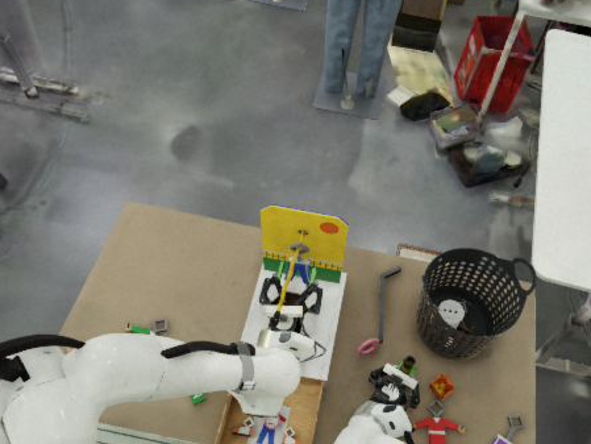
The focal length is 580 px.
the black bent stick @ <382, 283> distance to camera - 1.57 m
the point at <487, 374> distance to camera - 1.43 m
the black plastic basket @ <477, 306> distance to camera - 1.53 m
